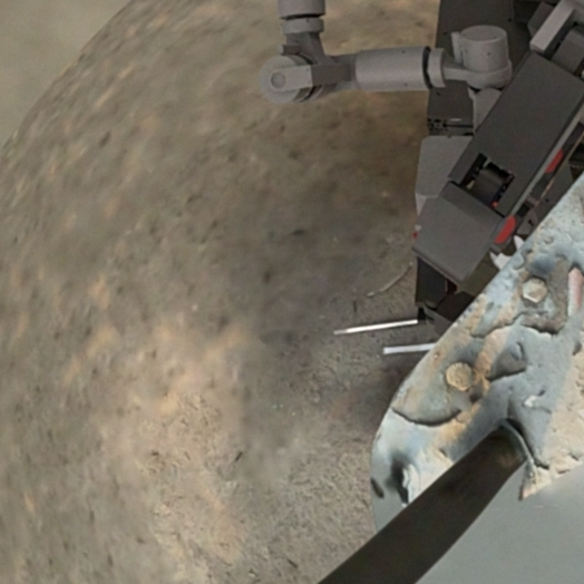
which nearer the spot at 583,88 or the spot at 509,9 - The spot at 583,88.
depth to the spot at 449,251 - 24.4 centimetres.
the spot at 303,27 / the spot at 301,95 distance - 11.1 centimetres.
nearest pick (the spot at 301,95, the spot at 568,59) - The spot at 568,59.
